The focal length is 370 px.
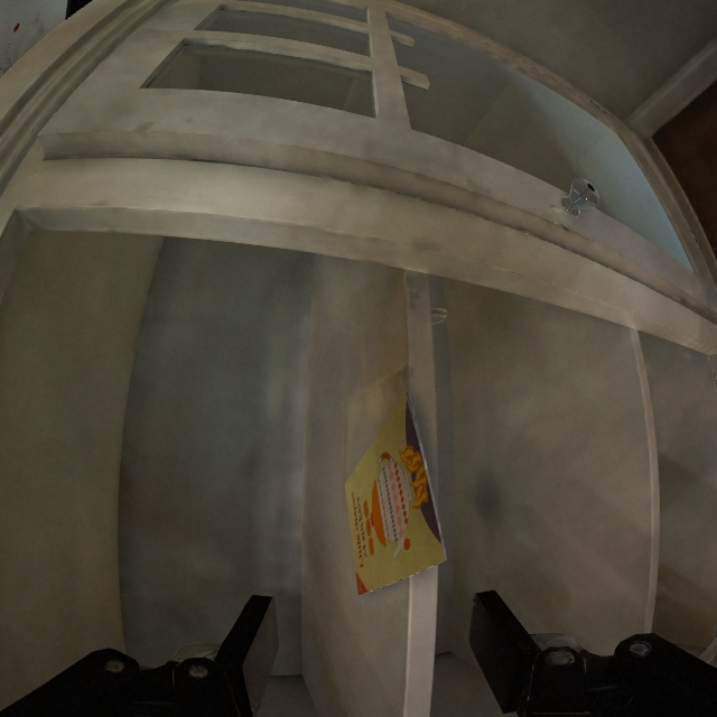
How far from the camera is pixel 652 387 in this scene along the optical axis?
0.53 metres

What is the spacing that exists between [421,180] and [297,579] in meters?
0.57

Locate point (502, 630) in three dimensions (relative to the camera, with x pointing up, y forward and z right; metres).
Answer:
(-0.069, 0.071, 0.037)

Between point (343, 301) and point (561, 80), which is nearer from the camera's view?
point (343, 301)

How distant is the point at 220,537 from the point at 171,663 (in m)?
0.52

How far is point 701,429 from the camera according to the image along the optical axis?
41.4 centimetres

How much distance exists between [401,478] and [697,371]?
1.932 feet

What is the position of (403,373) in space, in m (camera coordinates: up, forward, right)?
(-0.010, 0.239, 0.030)

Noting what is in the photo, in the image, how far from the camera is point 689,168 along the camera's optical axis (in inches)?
19.03

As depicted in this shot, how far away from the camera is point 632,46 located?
1.283ft

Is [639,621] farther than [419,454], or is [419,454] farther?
[639,621]

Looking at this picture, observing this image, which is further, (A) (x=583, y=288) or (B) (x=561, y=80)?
(B) (x=561, y=80)

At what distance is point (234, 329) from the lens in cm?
61.2

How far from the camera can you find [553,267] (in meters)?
0.27

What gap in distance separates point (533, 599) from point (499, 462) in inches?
8.82

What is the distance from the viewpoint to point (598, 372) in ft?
1.24

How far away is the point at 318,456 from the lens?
466 mm

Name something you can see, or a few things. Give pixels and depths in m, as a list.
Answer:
- printed card [391,555]: 0.213 m
